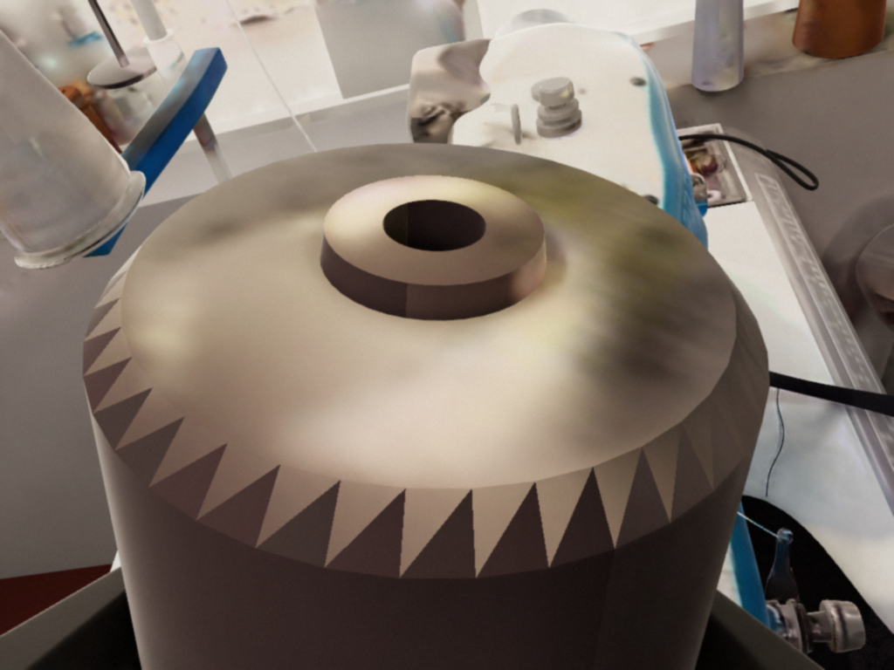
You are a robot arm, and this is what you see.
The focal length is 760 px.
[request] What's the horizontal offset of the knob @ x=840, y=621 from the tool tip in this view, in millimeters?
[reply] Right 115 millimeters
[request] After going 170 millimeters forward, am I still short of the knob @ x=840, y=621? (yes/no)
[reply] No
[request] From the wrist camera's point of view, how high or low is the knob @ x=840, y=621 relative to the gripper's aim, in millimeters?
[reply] Down 86 millimeters
